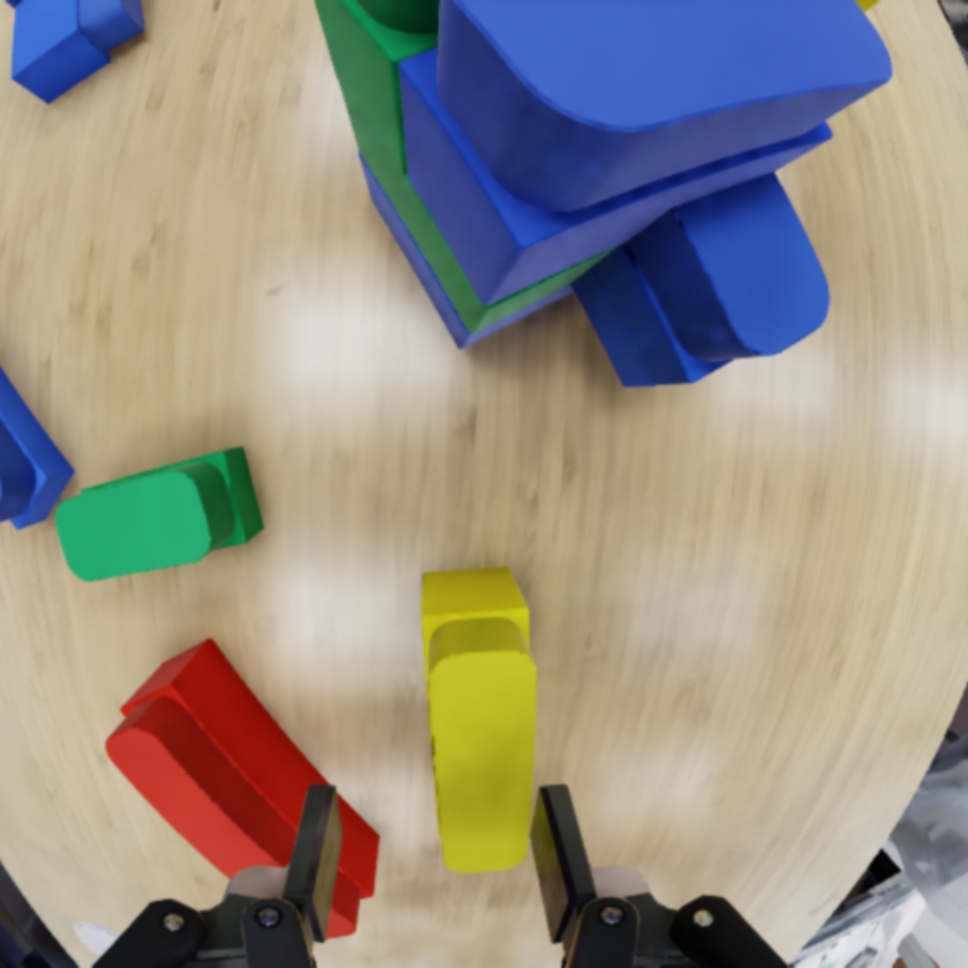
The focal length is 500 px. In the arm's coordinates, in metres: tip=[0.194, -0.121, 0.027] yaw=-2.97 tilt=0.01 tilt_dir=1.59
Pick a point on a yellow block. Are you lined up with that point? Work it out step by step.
Yellow block: at (494, 688)
Going straight down, the gripper lands at: (435, 740)
Offset right in the picture ≈ 0.015 m
Offset up in the picture ≈ 0.033 m
Picture right, in the arm's axes = (cos(yaw), sin(yaw)) = (cos(-2.97), sin(-2.97)) = (-0.985, -0.171)
Picture up, in the arm's axes = (-sin(yaw), cos(yaw)) = (0.171, -0.985)
Move = offset right · picture right + offset up · picture up = 0.015 · (-0.985, -0.171) + 0.033 · (0.171, -0.985) = (-0.009, -0.035) m
Target = tip + move = (0.194, -0.121) + (-0.009, -0.035) = (0.185, -0.156) m
Length of the move = √((-0.009)² + (-0.035)²) = 0.036 m
Lined up (within 0.02 m)? 0.036 ≥ 0.02, so no
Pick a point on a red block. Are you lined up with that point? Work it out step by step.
Red block: at (180, 758)
Going straight down, the gripper lands at: (435, 740)
Offset right in the picture ≈ -0.081 m
Offset up in the picture ≈ -0.002 m
Picture right, in the arm's axes = (cos(yaw), sin(yaw)) = (cos(-2.97), sin(-2.97)) = (-0.985, -0.171)
Picture up, in the arm's axes = (-sin(yaw), cos(yaw)) = (0.171, -0.985)
Move = offset right · picture right + offset up · picture up = -0.081 · (-0.985, -0.171) + (-0.002) · (0.171, -0.985) = (0.079, 0.016) m
Target = tip + move = (0.194, -0.121) + (0.079, 0.016) = (0.273, -0.105) m
Length of the move = √(0.079² + 0.016²) = 0.081 m
Lined up (within 0.02 m)? 0.081 ≥ 0.02, so no
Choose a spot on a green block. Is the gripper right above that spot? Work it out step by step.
Green block: at (153, 508)
Going straight down, the gripper lands at: (435, 740)
Offset right in the picture ≈ -0.083 m
Offset up in the picture ≈ 0.075 m
Picture right, in the arm's axes = (cos(yaw), sin(yaw)) = (cos(-2.97), sin(-2.97)) = (-0.985, -0.171)
Picture up, in the arm's axes = (-sin(yaw), cos(yaw)) = (0.171, -0.985)
Move = offset right · picture right + offset up · picture up = -0.083 · (-0.985, -0.171) + 0.075 · (0.171, -0.985) = (0.095, -0.060) m
Target = tip + move = (0.194, -0.121) + (0.095, -0.060) = (0.289, -0.181) m
Length of the move = √(0.095² + (-0.060)²) = 0.112 m
Lined up (within 0.02 m)? 0.112 ≥ 0.02, so no
